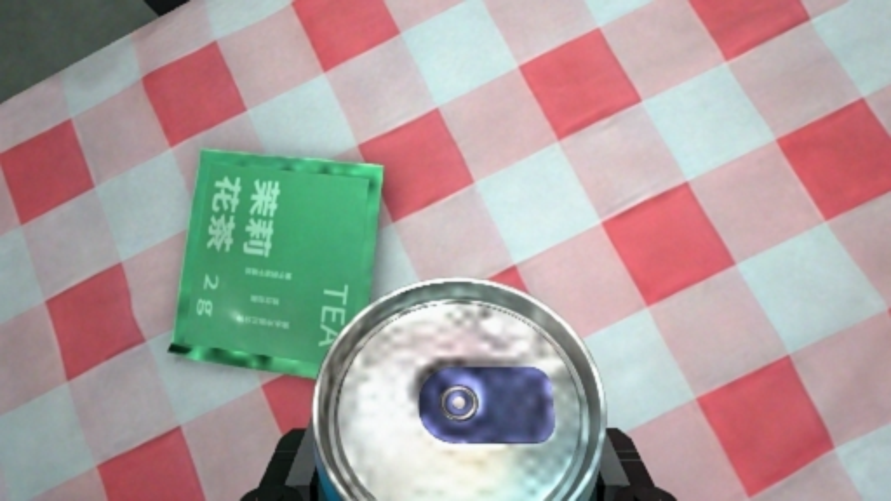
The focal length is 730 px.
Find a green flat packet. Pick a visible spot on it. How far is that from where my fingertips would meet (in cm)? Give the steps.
Where the fingertips would meet: at (455, 447), depth ≈ 18.1 cm
Green flat packet: at (288, 254), depth ≈ 31.6 cm
Ahead = object depth - fingertip depth = 31.6 - 18.1 = 13.5 cm
Right of the fingertips ≈ -7.1 cm
Down from the fingertips ≈ -4.7 cm
Distance = sqrt(ahead^2 + right^2 + down^2) = sqrt(13.5^2 + (-7.1)^2 + (-4.7)^2) = 16.0 cm
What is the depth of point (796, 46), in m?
0.318
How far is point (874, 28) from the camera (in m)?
0.313
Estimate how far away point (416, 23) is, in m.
0.339
